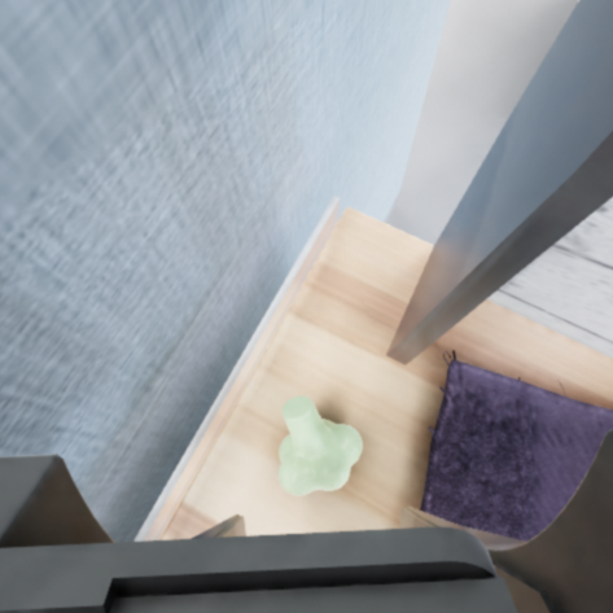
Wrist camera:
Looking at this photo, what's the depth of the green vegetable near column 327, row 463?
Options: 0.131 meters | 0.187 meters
0.187 meters
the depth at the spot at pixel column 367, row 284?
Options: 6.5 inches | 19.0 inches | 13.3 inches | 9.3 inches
9.3 inches
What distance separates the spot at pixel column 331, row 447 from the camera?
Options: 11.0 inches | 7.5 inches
7.5 inches
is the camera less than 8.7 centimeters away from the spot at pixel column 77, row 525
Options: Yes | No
Yes
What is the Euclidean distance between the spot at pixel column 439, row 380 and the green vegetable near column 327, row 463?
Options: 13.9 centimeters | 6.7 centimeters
6.7 centimeters
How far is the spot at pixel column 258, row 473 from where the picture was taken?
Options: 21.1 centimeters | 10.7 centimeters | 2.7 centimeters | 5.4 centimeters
21.1 centimeters
